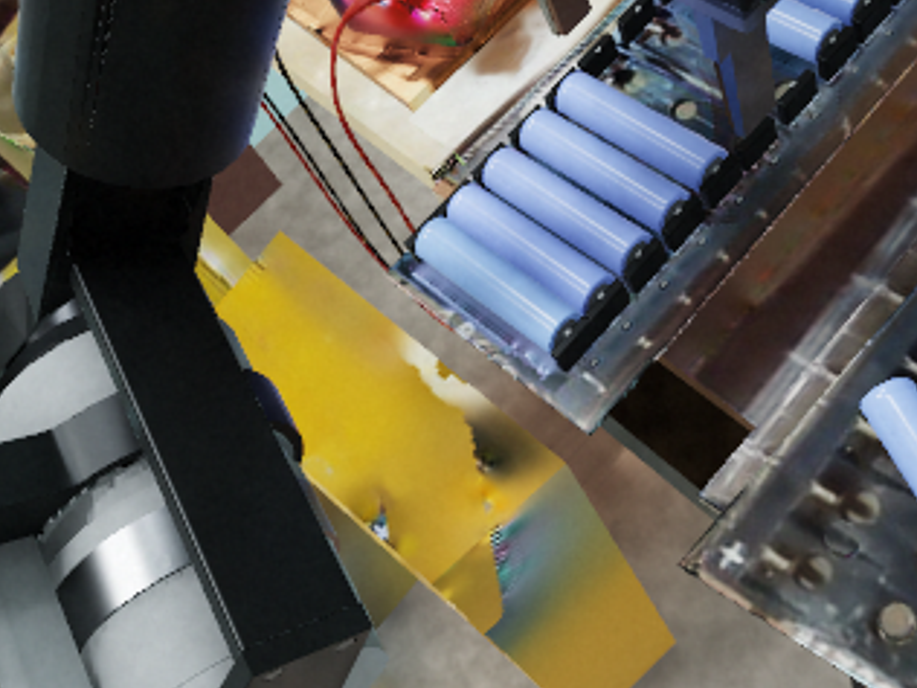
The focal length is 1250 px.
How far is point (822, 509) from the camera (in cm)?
37.9
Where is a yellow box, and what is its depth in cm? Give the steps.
Position in the image: (410, 494)
Edges: (380, 544), (501, 409)
Apparent size = √((501 − 380)² + (544 − 409)²) = 181 px
True size ≈ 11.4 cm
Depth = focal length × true size / apparent size = 1250 × 11.4 / 181 = 78.7 cm
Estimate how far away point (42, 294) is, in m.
0.355
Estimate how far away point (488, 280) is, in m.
0.433
